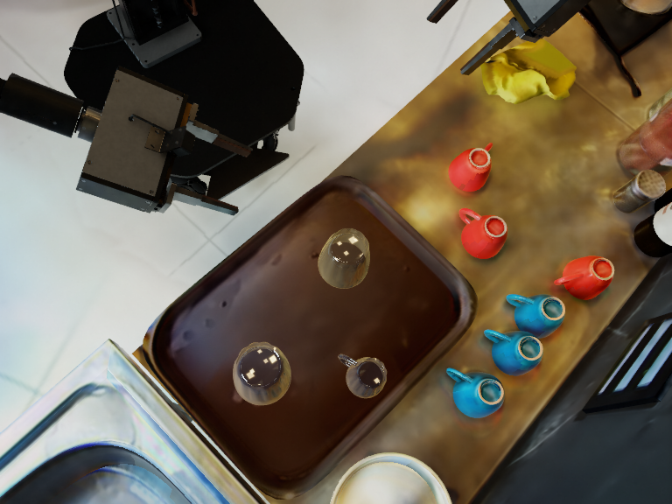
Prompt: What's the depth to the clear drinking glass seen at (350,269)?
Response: approx. 30.4 inches

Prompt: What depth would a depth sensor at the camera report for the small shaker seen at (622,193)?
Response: approx. 35.4 inches

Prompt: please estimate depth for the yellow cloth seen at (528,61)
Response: approx. 37.6 inches

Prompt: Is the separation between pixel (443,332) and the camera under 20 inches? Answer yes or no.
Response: no

